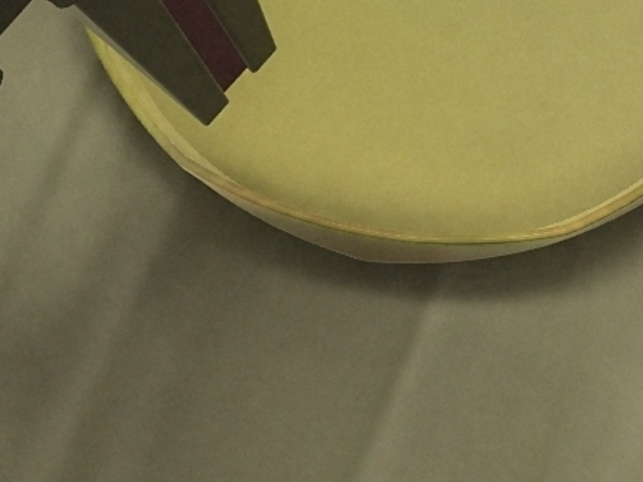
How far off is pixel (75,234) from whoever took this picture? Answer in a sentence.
The camera sees pixel (75,234) at a depth of 0.534 metres.
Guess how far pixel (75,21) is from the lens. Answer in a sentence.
Pixel (75,21) has a depth from the camera of 0.549 metres.
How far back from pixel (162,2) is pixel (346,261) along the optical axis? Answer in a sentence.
Taking pixel (162,2) as the reference, pixel (346,261) is farther away by 0.083 metres.
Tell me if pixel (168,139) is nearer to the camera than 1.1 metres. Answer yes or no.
yes
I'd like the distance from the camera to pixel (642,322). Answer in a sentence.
Looking through the camera, pixel (642,322) is about 0.529 metres away.
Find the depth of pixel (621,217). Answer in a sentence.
The camera's distance to pixel (621,217) comes out to 0.537 metres.
